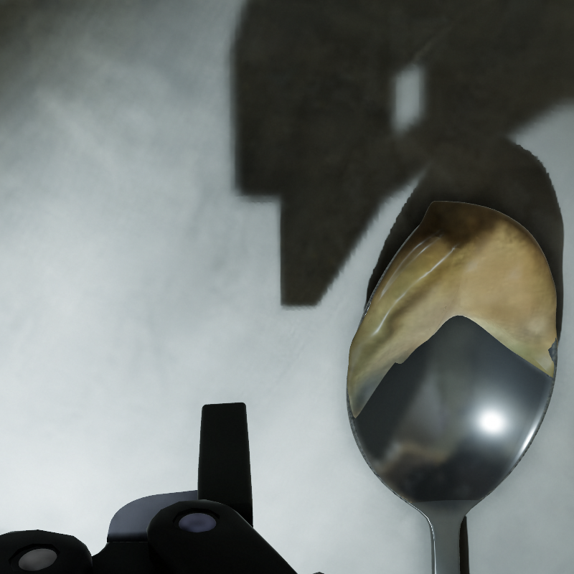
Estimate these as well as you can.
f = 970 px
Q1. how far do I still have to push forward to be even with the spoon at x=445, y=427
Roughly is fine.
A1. About 3 centimetres.

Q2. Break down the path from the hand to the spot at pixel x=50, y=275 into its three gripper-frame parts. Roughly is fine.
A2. 7 centimetres left; 2 centimetres up; 4 centimetres forward.

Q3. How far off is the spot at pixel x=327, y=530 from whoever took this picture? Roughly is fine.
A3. About 21 centimetres.

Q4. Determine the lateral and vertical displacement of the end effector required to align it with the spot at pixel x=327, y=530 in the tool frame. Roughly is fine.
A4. 1 centimetre left; 4 centimetres down.

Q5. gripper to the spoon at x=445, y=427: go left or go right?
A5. Right.

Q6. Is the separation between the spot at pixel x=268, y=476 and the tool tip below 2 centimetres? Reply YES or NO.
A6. NO.

